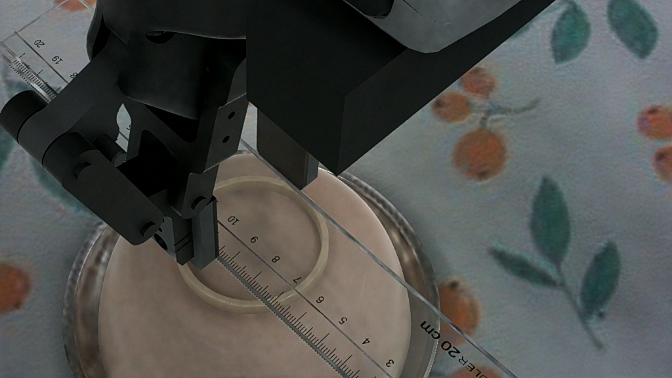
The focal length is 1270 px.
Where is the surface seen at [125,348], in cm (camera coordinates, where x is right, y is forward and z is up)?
(-7.3, 44.1, -5.5)

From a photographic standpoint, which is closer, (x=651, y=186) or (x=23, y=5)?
(x=651, y=186)

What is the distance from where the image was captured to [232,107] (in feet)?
1.067

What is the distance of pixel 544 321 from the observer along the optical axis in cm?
49.9

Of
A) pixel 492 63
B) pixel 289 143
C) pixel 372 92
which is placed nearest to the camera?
pixel 372 92

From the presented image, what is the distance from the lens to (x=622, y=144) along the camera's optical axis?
54.7cm

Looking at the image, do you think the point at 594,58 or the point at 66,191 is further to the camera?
the point at 594,58

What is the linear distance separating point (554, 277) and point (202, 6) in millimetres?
275

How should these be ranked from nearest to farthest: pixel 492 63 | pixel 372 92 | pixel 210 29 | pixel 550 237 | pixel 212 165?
pixel 372 92 → pixel 210 29 → pixel 212 165 → pixel 550 237 → pixel 492 63

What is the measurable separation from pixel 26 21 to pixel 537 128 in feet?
0.760

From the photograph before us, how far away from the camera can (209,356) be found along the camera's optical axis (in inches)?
16.62

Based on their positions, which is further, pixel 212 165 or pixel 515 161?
pixel 515 161

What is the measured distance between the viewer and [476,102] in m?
0.555

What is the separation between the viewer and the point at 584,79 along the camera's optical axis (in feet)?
1.854

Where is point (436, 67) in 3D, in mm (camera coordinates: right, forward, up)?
(19, 241, 23)

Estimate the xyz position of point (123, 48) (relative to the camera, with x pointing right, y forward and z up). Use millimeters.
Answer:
(-51, 301, 33)

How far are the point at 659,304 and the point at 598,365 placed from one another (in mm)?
39

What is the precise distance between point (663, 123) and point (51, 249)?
0.267 meters

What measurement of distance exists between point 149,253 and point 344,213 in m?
0.070

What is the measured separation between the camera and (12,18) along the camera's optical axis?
56.7 cm

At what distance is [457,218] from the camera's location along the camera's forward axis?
52.2cm

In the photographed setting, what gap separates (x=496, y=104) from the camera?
555 mm

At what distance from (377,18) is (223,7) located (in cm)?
6.0
